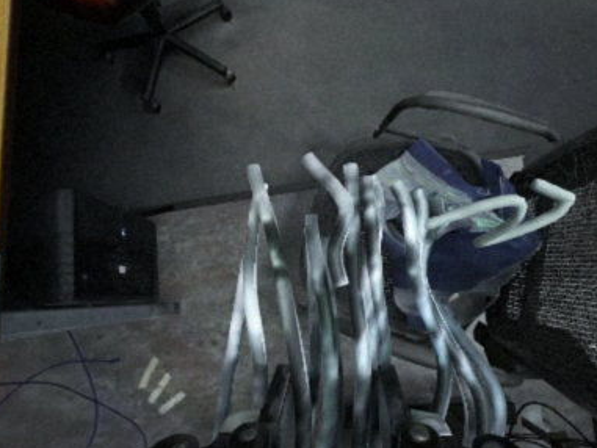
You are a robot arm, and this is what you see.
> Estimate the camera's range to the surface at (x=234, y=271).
The surface at (x=234, y=271) sits about 1.376 meters away.
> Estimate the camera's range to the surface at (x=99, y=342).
The surface at (x=99, y=342) sits about 1.381 meters away.
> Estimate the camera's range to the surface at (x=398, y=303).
The surface at (x=398, y=303) sits about 0.785 meters away.
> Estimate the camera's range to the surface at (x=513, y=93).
The surface at (x=513, y=93) sits about 1.397 meters away.
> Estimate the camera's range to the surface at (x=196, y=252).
The surface at (x=196, y=252) sits about 1.411 meters away.
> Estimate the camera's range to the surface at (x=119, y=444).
The surface at (x=119, y=444) sits about 1.295 meters away.
